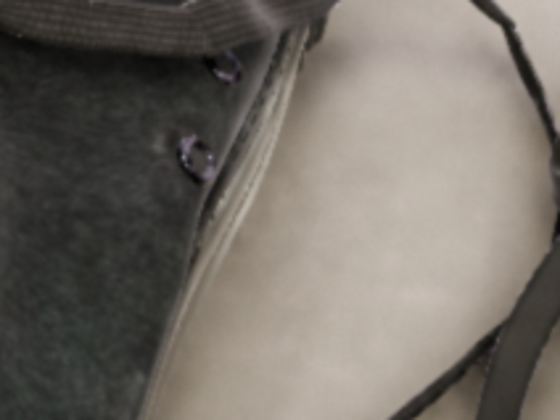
- am i right that the spot at pixel [310, 128] is further from camera than the lace located at [56, 19]
- Yes.
- am i right that the spot at pixel [474, 249] is further from camera than the spot at pixel [104, 106]
- Yes.
- am i right that the spot at pixel [460, 35] is further from camera than the spot at pixel [254, 239]
- Yes.
- am i right that the spot at pixel [70, 141] is further from camera than the spot at pixel [408, 85]
- No.
- What is the true 3D distance from the lace located at [56, 19] to the spot at pixel [474, 249]?
- 9.1 cm.
